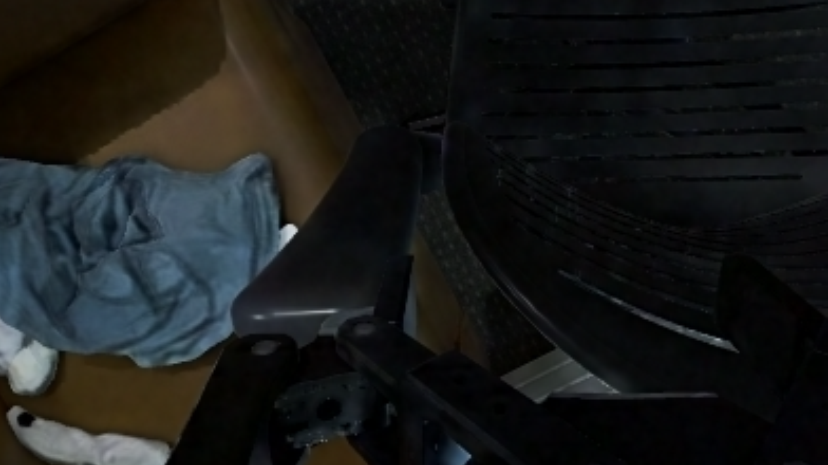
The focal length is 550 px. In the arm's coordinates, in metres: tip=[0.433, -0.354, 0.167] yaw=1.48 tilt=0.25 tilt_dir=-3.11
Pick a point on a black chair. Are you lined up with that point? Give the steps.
Black chair: at (533, 250)
Going straight down, the gripper lands at: (527, 227)
Error right in the picture ≈ 0.001 m
Error up in the picture ≈ -0.008 m
Picture right, in the arm's axes = (cos(yaw), sin(yaw)) = (cos(1.48), sin(1.48)) = (0.091, 0.996)
Picture up, in the arm's axes = (-sin(yaw), cos(yaw)) = (-0.996, 0.091)
Move = error right · picture right + error up · picture up = 0.001 · (0.091, 0.996) + (-0.008) · (-0.996, 0.091) = (0.008, 0.000) m
Target = tip + move = (0.433, -0.354) + (0.008, 0.000) = (0.441, -0.354) m
Length of the move = √(0.008² + 0.000²) = 0.008 m
Lined up (within 0.02 m)? 0.008 < 0.02, so yes
